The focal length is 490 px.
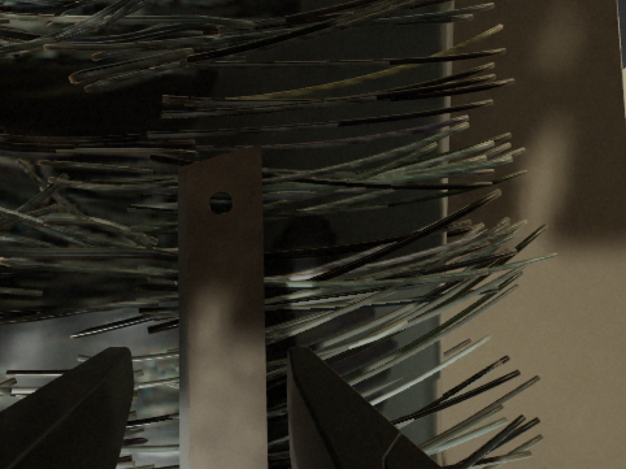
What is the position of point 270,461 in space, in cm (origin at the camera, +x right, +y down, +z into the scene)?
(-1.1, 5.9, 12.4)

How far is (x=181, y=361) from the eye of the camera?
0.10 m

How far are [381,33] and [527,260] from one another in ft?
0.25

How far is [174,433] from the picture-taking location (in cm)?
11.9

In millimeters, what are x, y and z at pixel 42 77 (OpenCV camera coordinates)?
(-69, -40, 120)

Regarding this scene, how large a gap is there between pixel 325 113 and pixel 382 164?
0.02 meters

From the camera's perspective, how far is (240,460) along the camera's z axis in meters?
0.10

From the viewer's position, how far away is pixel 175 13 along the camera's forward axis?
0.404ft

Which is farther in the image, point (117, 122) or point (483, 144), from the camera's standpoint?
point (483, 144)

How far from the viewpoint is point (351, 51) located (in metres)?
0.14

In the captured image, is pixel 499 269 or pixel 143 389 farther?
pixel 499 269

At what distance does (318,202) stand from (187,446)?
0.224 feet

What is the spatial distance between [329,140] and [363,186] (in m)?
0.01

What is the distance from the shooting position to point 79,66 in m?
0.12

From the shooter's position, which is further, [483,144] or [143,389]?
[483,144]

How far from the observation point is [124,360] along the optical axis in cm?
8.7

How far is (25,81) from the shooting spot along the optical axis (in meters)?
0.12

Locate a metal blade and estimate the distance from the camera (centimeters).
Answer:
[207,246], 10.3 centimeters
